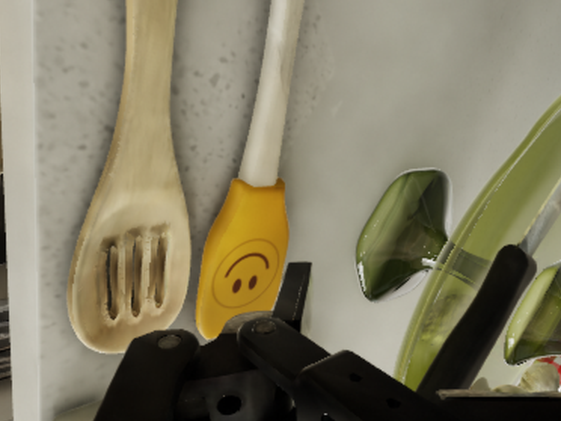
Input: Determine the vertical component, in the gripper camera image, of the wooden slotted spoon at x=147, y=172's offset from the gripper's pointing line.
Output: It's 1.9 centimetres up.
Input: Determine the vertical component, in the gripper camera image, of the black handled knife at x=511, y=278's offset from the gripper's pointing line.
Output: It's 4.2 centimetres down.
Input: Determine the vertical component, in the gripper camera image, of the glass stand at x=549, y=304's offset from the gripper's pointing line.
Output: It's 9.3 centimetres down.
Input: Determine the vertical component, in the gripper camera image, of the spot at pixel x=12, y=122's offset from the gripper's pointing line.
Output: It's 4.1 centimetres up.
